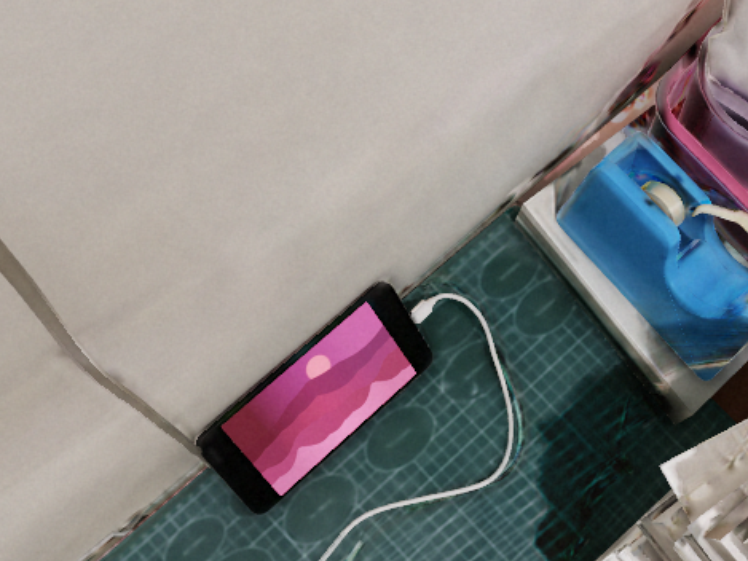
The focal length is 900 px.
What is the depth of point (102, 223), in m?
0.294
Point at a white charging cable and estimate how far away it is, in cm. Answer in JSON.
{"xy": [426, 309], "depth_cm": 61.8}
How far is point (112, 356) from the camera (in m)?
0.382
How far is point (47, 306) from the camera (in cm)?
28.5
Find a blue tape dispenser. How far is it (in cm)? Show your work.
Position in the image: (640, 190)
Edge pixels: (625, 297), (723, 207)
Size in the image = √((723 − 625)² + (297 − 207)²) = 133 px
Physical size ≈ 9.3 cm
Depth = focal length × physical size ÷ size in the image = 900 × 9.3 ÷ 133 = 62.9 cm
